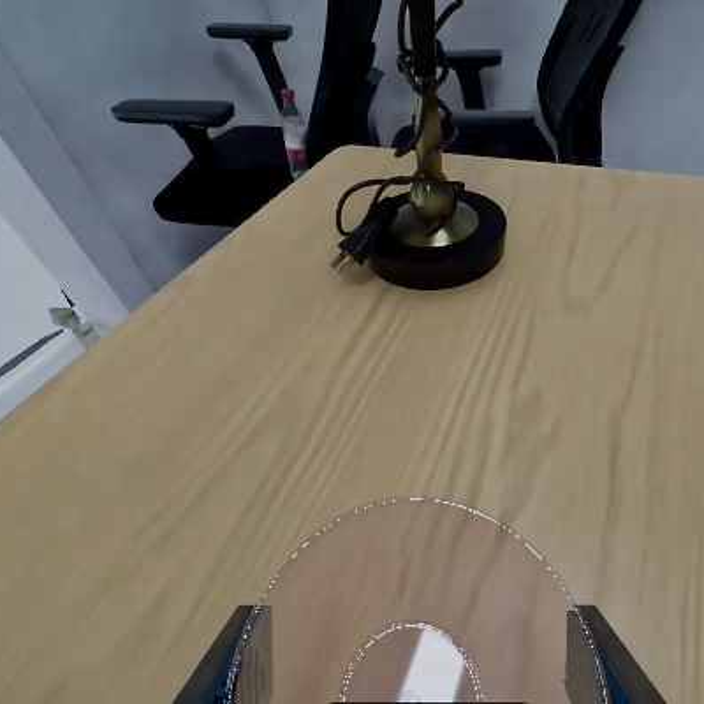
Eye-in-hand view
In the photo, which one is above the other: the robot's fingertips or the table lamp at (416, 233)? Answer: The table lamp at (416, 233) appears above the robot's fingertips in the photo.
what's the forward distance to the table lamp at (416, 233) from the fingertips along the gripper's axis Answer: 10.1in more.
